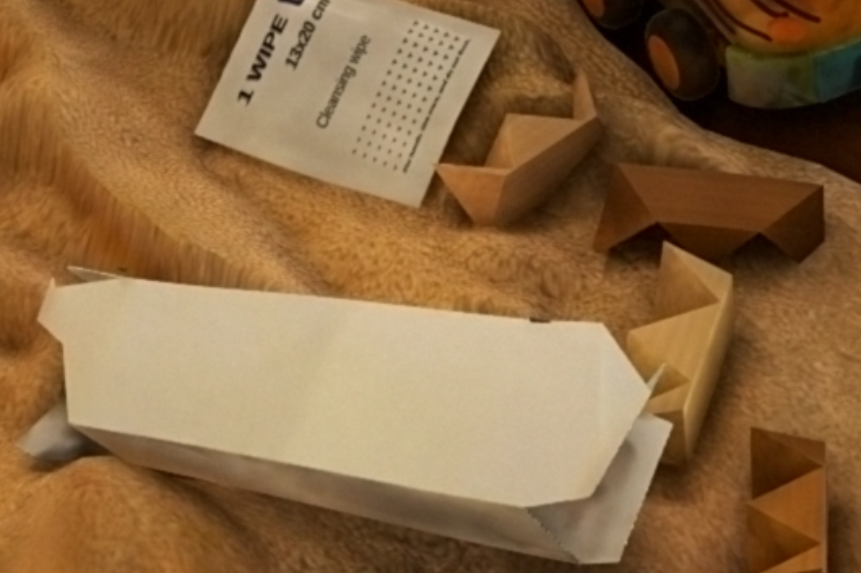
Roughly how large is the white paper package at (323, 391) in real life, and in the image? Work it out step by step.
True size: about 17.6 cm
Edge pixels: (58, 340), (659, 457)
Apparent size = sqrt((659 - 58)^2 + (457 - 340)^2) = 612 px
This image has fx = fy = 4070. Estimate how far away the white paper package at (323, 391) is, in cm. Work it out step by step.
Distance = focal length * true size / apparent size = 4070 * 17.6 / 612 = 117.0 cm
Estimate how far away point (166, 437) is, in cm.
112.3
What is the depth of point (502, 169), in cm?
121.9
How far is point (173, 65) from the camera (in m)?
1.302
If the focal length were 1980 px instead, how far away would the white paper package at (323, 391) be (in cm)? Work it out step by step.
Distance = focal length * true size / apparent size = 1980 * 17.6 / 612 = 56.9 cm
